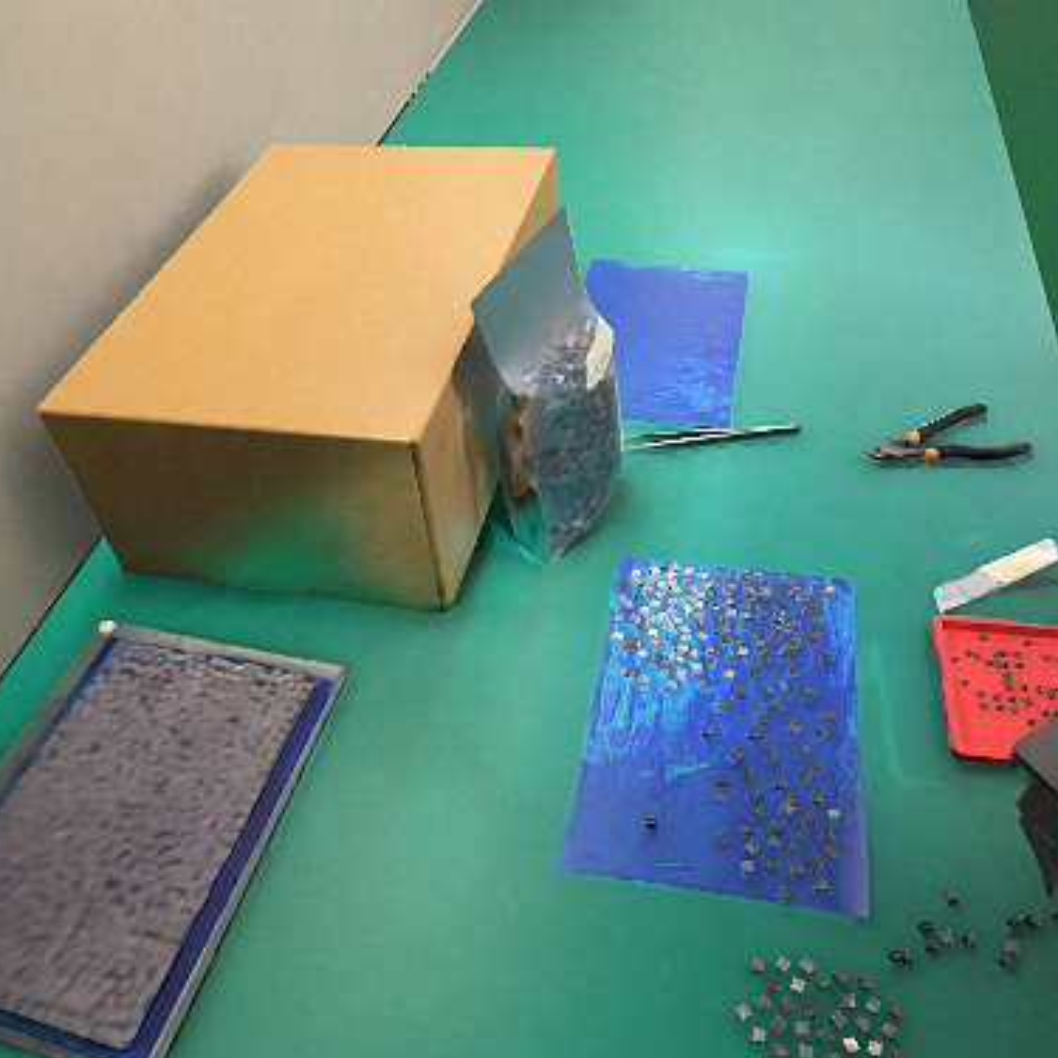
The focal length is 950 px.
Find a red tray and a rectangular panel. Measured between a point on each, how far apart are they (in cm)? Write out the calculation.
Red tray: at (977, 729), depth: about 53.3 cm
Rectangular panel: at (128, 813), depth: about 54.0 cm
Offset across the image: about 48.2 cm
Depth offset = 54.0 - 53.3 = 0.7 cm
Total distance = sqrt(offset across the image^2 + depth offset^2) = sqrt(48.2^2 + 0.7^2) = 48.2 cm
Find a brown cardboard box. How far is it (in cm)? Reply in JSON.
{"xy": [337, 376], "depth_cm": 57.3}
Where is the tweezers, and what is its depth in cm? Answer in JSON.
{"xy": [706, 441], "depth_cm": 72.0}
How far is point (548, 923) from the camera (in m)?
0.485
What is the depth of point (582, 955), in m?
0.473
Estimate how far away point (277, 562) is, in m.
0.634
